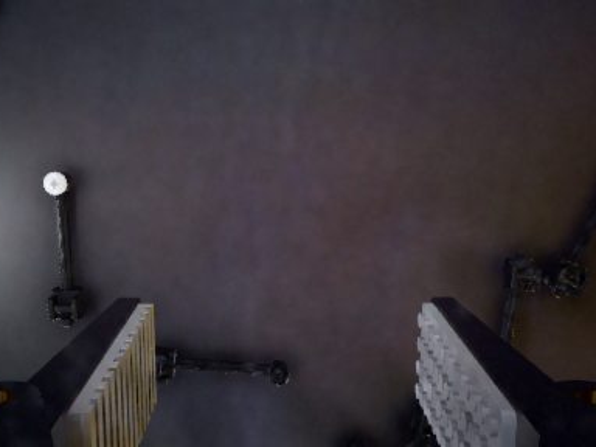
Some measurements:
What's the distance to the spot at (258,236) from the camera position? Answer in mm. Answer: 236 mm
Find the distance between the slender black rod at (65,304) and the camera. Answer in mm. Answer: 228 mm
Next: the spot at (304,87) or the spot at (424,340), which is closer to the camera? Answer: The spot at (424,340)
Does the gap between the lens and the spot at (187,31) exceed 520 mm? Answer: Nope
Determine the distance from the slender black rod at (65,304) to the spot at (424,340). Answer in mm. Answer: 128 mm
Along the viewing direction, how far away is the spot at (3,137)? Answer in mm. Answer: 226 mm
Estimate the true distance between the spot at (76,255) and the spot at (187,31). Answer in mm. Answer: 81 mm
